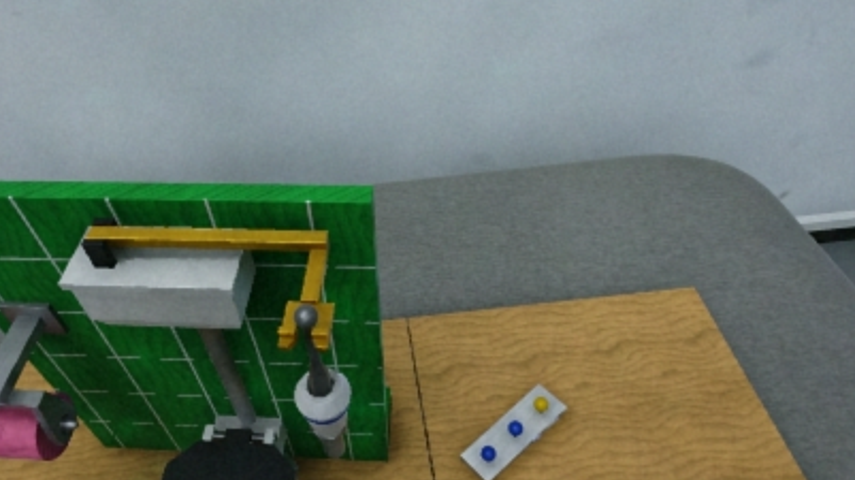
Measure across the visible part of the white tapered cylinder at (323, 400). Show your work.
Physical span ≈ 2.0 cm
Opposite edges: (294, 396), (347, 405)
Span in the image = sqrt((347 - 294)^2 + (405 - 396)^2) = 54 px
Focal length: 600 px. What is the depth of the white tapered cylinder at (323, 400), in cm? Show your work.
Depth = focal length * physical span / span in the image = 600 * 2.0 / 54 = 22.2 cm
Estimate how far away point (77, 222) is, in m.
0.242
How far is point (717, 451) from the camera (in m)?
0.391
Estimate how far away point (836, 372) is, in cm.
46.1
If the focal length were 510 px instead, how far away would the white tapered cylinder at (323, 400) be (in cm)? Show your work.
Depth = focal length * physical span / span in the image = 510 * 2.0 / 54 = 18.9 cm
